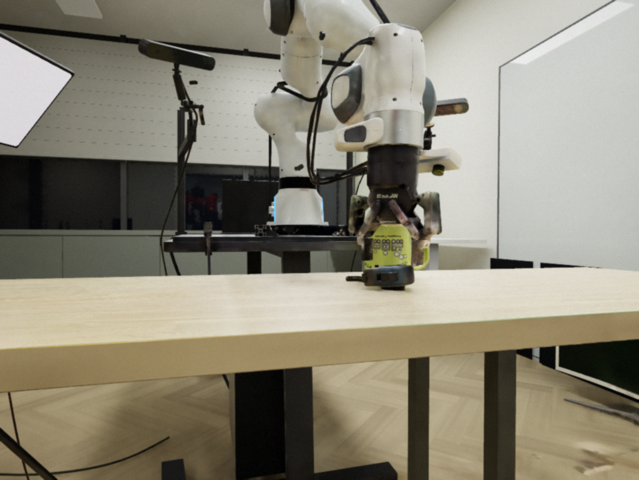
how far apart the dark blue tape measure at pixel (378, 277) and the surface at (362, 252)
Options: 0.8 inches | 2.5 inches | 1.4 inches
2.5 inches
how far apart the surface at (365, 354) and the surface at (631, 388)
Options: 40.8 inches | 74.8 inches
74.8 inches
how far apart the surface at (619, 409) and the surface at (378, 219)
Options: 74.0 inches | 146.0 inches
74.0 inches
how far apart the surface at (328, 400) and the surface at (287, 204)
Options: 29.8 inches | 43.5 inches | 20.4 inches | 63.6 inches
43.5 inches
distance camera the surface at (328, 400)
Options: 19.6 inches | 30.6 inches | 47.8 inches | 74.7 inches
74.7 inches
